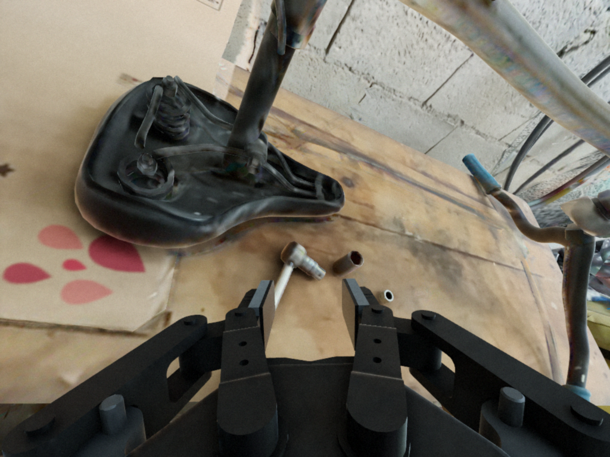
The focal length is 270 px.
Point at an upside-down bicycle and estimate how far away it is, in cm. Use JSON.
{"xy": [169, 149], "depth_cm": 21.8}
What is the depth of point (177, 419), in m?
0.063
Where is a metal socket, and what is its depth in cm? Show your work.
Location: (342, 270)
Edge pixels: (334, 271), (362, 255)
Size in pixels = sqrt((362 - 334)^2 + (271 - 255)^2) = 32 px
True size ≈ 4.1 cm
Depth = focal length * true size / size in pixels = 270 * 4.1 / 32 = 34.6 cm
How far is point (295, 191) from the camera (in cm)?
31.4
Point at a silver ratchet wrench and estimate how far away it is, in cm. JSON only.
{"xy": [298, 259], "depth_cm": 29.1}
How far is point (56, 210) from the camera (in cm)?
22.6
